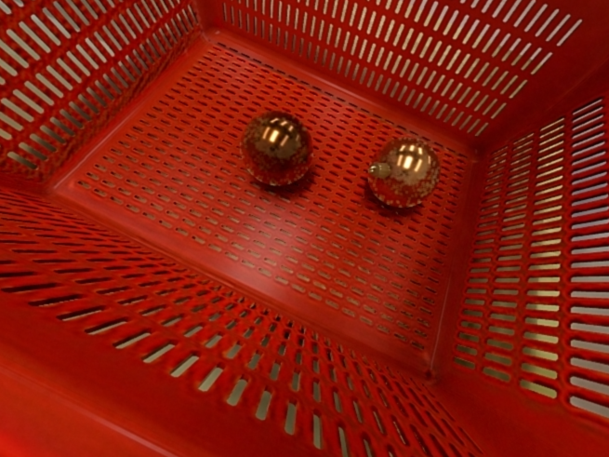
<question>depth of the shiny bronze ball ornament near (268, 152)</question>
<answer>134 mm</answer>
<question>Estimate how far from the lens pixel (167, 210) is.</question>
<answer>165 mm</answer>
<question>Tell me the distance from the viewpoint to pixel (197, 244).</question>
<answer>160 mm</answer>
<question>What is the direct line distance between the shiny bronze ball ornament near (268, 152) and pixel (141, 265)?</question>
<answer>85 mm</answer>
